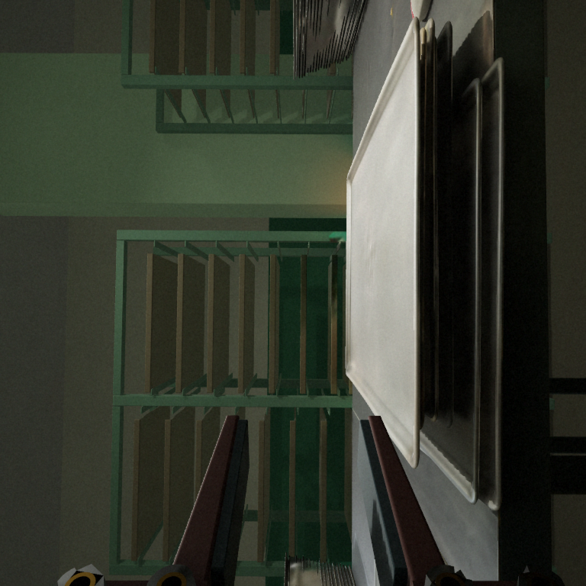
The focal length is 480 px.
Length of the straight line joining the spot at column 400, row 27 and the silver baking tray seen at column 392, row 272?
Looks like 45.5 cm.
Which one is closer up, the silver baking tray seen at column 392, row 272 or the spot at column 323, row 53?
The silver baking tray seen at column 392, row 272 is closer.
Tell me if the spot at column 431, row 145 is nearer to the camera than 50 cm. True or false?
True.
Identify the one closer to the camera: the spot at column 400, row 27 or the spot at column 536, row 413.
That would be the spot at column 536, row 413.
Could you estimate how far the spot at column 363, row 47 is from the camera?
It's about 108.5 cm away.
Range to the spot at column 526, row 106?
36.7 cm.
